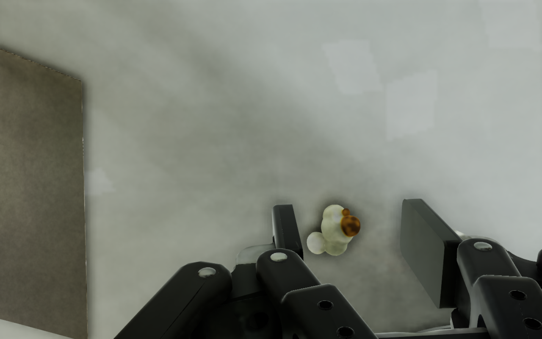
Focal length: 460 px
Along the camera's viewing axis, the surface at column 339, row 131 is 0.172 m out.
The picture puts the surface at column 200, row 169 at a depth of 0.174 m.
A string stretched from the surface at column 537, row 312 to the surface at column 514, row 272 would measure 0.023 m.
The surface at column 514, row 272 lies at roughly 0.109 m from the camera.
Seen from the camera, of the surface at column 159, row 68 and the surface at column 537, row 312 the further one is the surface at column 159, row 68.
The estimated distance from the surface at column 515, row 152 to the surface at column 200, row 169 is 0.121 m.
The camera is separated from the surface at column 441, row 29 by 0.162 m.
